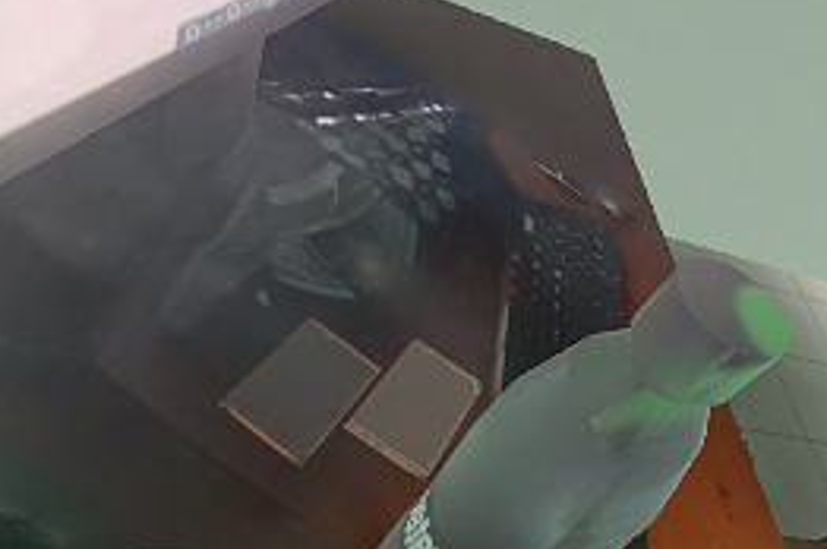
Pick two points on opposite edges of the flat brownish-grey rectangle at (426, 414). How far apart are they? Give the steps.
Real size ≈ 5.8 cm
Endpoints: (379, 382), (454, 433)
Apparent size = sqrt((454 - 379)^2 + (433 - 382)^2) = 91 px
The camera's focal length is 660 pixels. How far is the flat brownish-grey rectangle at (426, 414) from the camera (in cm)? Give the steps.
Distance = focal length * real size / apparent size = 660 * 5.8 / 91 = 42.1 cm
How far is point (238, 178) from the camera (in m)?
0.468
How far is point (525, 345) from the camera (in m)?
0.468
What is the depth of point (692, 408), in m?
0.170
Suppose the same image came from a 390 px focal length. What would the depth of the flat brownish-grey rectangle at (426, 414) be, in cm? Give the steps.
Distance = focal length * real size / apparent size = 390 * 5.8 / 91 = 24.9 cm
